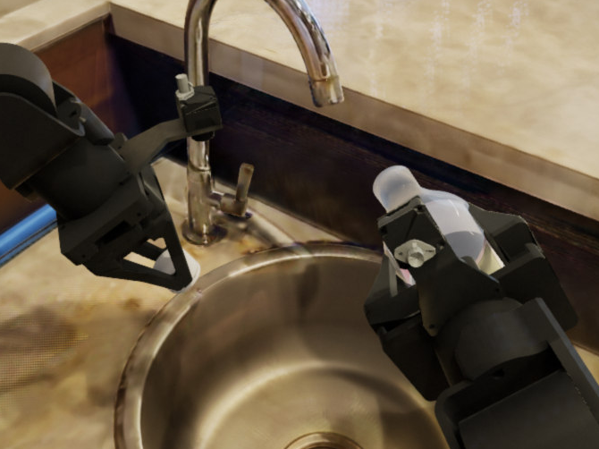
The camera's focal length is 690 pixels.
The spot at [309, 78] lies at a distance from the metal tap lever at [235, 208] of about 0.25 m.
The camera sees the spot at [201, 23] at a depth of 0.61 m.
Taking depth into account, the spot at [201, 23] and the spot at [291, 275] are 0.30 m apart.
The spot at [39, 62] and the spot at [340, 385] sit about 0.53 m from each other.
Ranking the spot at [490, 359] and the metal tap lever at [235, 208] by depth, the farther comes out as the metal tap lever at [235, 208].
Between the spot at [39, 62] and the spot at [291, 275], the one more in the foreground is the spot at [39, 62].
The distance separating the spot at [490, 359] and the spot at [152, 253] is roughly 0.29 m.
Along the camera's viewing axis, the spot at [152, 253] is 0.54 m out.
